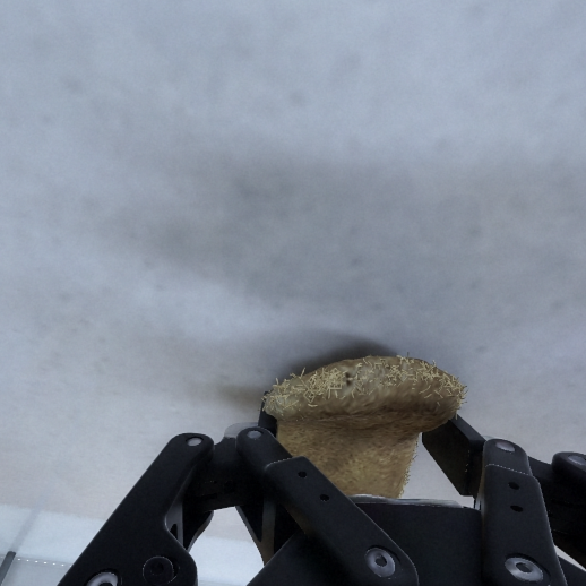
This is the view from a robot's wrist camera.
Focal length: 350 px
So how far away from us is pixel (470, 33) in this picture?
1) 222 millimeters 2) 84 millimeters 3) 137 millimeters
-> 2)
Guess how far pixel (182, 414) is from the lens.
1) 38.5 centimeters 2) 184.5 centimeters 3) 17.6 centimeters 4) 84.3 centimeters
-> 3)
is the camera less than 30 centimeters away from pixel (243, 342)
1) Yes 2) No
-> 1)
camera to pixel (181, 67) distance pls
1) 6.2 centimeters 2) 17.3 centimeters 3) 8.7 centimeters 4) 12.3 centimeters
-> 3)
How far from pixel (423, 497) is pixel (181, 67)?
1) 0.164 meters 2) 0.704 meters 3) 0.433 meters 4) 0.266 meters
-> 4)
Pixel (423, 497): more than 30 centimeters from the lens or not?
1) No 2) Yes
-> 1)
